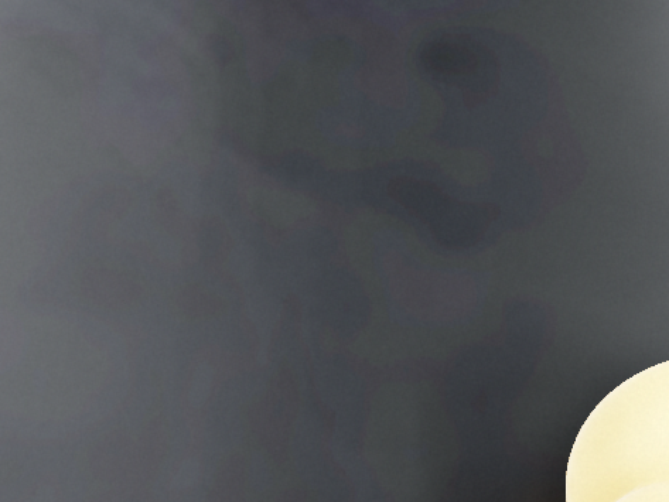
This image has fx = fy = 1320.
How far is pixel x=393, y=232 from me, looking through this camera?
21.9 centimetres
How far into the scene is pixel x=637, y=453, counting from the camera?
16.3 centimetres
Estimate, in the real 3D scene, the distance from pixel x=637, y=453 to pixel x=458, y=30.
10.2 centimetres
